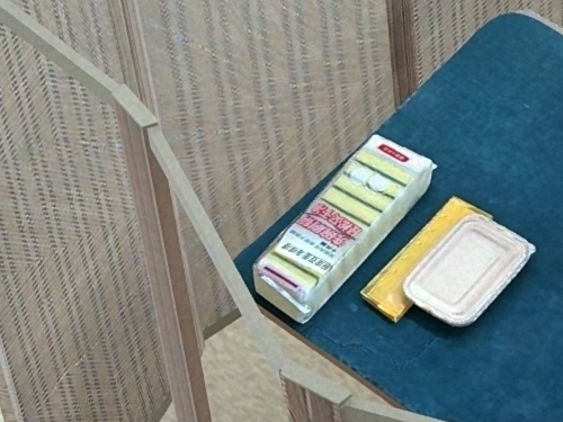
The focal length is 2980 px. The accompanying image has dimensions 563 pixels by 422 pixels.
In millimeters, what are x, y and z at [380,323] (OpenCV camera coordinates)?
(146, 167, 4424)

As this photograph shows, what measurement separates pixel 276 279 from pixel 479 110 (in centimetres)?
48.2

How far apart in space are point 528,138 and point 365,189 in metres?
0.297

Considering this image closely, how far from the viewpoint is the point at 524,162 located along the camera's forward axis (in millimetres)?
4587

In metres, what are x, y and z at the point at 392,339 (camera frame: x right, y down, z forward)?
(0.164, 0.190, 4.404)

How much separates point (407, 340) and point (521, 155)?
1.267 feet

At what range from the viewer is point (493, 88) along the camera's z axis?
4.683 meters

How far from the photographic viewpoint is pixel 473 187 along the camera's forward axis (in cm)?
456.6

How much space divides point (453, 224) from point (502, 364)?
259 mm

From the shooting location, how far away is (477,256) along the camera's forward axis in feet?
14.596

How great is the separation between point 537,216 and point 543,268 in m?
0.098

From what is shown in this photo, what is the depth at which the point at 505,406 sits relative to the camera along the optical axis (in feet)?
14.155

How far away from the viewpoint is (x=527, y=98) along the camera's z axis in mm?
4665

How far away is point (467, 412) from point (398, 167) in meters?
0.420

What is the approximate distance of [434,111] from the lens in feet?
15.302

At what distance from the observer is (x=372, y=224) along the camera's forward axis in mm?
4452

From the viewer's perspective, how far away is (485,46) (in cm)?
473.7

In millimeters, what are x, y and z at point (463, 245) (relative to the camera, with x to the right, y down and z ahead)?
(273, 52, 4463)
